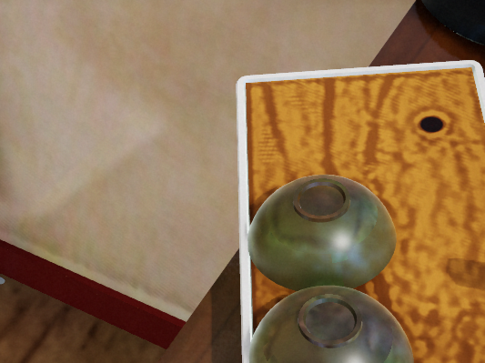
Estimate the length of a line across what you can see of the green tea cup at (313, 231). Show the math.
Real span ≈ 8.0 cm
Endpoints: (247, 235), (394, 228)
Span in the image = √((394 - 247)² + (235 - 228)²) = 147 px
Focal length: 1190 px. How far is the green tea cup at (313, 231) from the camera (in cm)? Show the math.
Distance = focal length × real span / span in the image = 1190 × 8.0 / 147 = 64.8 cm
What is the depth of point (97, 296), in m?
1.715
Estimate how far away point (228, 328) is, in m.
0.660
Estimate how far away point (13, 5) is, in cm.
138.5
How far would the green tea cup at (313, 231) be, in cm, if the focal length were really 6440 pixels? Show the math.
Distance = focal length × real span / span in the image = 6440 × 8.0 / 147 = 350.5 cm
